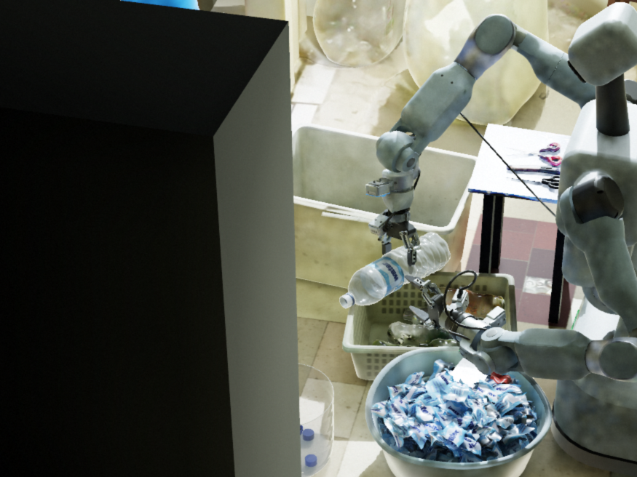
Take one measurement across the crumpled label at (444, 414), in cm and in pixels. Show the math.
Actual size ~ 12.2 cm
Edge pixels: (417, 420), (466, 411)
Apparent size = sqrt((466 - 417)**2 + (420 - 411)**2) = 50 px
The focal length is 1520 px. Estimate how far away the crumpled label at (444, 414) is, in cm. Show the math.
Distance = focal length * actual size / apparent size = 1520 * 12.2 / 50 = 370.9 cm
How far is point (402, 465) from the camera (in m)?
3.53
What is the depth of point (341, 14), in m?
5.19
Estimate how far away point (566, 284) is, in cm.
424.4
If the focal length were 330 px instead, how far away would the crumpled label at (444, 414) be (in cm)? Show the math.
Distance = focal length * actual size / apparent size = 330 * 12.2 / 50 = 80.5 cm
